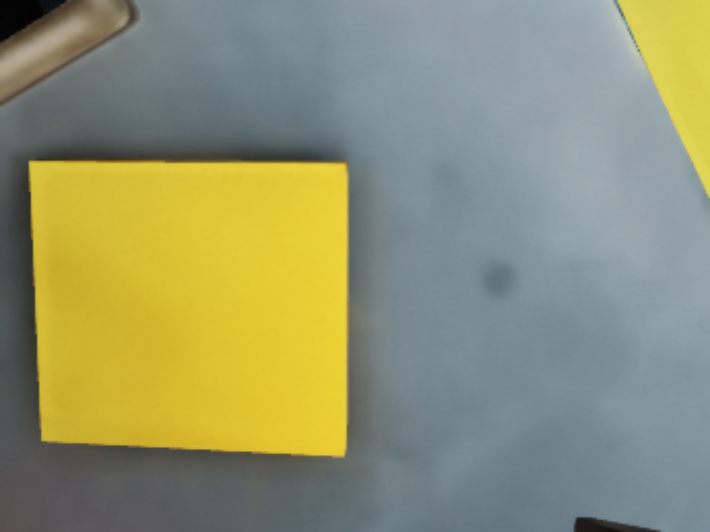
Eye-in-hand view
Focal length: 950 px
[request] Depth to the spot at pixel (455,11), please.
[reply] Roughly 0.235m.
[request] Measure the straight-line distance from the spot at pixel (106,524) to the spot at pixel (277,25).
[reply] Roughly 0.147m.
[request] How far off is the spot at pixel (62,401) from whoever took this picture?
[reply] Roughly 0.257m.
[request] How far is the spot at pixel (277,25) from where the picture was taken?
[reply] Roughly 0.240m.
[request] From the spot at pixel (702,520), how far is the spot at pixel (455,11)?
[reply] Roughly 0.148m.
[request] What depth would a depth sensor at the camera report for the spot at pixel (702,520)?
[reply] Roughly 0.255m.
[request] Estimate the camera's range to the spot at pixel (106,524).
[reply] Roughly 0.272m.
